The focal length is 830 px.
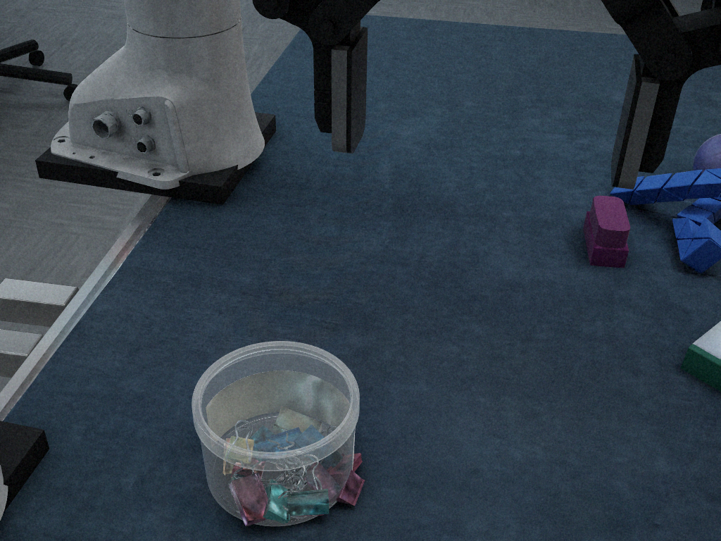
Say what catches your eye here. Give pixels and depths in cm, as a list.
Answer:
- magenta block (610,241): 74.9 cm

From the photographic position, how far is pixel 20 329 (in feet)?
5.955

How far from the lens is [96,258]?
6.686ft

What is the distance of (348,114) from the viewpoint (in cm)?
27.1

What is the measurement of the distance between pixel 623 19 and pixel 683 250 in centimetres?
57.3

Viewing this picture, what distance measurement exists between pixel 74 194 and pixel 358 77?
85.04 inches

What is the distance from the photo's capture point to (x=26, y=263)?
201.5 cm

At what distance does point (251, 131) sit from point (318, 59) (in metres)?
0.615

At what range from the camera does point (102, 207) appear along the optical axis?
7.309ft

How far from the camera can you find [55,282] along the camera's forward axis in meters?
1.956

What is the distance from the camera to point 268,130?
940 mm

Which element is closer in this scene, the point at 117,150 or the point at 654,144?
the point at 654,144

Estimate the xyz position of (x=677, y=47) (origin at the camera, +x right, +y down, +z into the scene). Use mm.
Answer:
(89, -63, 234)

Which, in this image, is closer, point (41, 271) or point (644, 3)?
point (644, 3)

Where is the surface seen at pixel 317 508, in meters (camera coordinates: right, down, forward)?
(-0.027, 0.148, 0.521)

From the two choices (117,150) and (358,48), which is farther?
(117,150)

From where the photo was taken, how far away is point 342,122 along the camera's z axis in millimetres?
273

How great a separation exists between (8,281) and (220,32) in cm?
30.8
